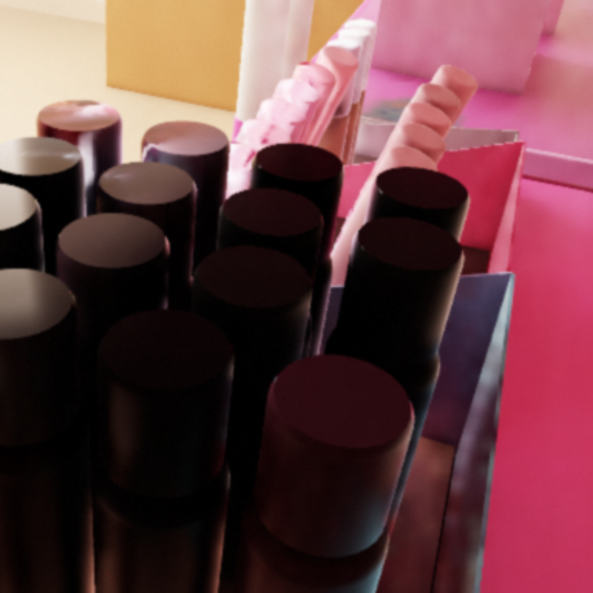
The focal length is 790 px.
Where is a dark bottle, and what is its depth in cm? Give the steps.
Position in the image: (332, 428)
Edges: (258, 467), (393, 496)
Size in pixels = √((393 - 258)² + (496 - 467)²) = 138 px
Real size ≈ 2.9 cm
Depth = focal length × real size / size in pixels = 790 × 2.9 / 138 = 16.6 cm
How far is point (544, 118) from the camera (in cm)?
65.7
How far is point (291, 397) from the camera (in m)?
0.161
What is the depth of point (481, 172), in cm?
44.1
